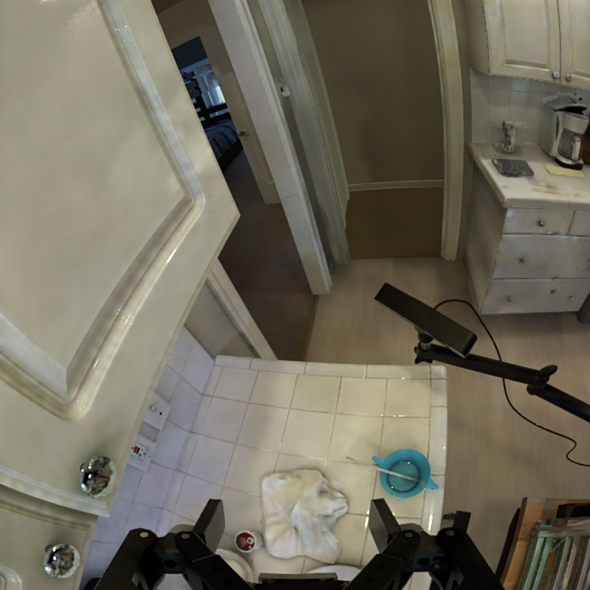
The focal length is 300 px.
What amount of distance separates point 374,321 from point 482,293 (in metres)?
0.715

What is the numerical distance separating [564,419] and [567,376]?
27.6 cm

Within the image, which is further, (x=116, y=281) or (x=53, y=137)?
(x=116, y=281)

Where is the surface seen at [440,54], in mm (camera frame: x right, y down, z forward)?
(731, -1205, 1041)

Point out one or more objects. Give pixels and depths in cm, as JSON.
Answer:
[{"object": "coffee maker", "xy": [565, 108], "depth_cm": 83.3}, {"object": "crumpled white cloth", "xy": [291, 507], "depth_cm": 50.8}]

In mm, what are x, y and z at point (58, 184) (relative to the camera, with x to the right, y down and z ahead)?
(-150, -70, 141)

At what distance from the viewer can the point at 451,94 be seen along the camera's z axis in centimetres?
119.0

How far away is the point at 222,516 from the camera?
0.136 m

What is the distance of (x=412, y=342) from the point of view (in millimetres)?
1712

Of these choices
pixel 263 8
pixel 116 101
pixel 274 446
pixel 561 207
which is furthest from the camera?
pixel 263 8

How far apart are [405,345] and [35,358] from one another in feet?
5.919

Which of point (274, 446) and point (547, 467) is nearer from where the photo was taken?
point (274, 446)

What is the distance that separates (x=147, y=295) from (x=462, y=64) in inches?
68.66

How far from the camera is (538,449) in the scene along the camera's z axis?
1.043 metres

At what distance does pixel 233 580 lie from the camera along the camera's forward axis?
70 millimetres

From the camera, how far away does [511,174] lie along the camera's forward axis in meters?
1.075

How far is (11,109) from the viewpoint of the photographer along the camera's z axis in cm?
9.5

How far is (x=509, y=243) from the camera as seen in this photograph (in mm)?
1165
